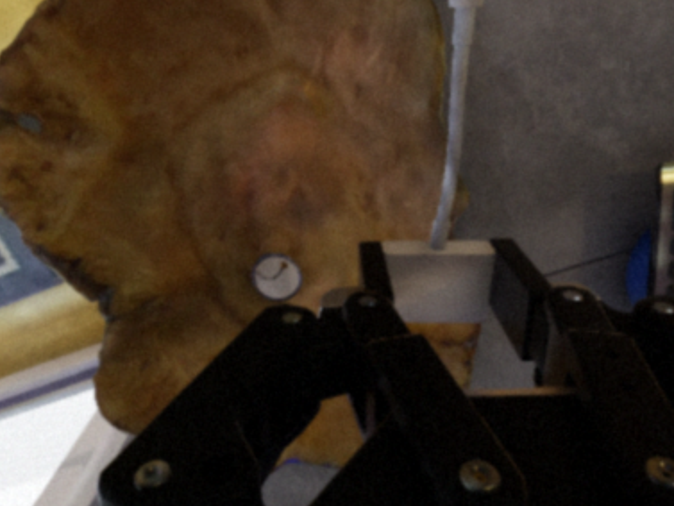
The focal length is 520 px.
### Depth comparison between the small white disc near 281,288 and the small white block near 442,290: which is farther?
small white disc

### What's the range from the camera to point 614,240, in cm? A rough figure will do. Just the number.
32

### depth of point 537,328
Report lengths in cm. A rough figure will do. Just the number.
13

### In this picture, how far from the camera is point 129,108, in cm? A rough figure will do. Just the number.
26

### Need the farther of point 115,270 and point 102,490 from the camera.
point 115,270

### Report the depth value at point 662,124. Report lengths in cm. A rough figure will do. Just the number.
30

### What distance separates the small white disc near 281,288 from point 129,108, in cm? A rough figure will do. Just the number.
13

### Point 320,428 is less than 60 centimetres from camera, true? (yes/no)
yes

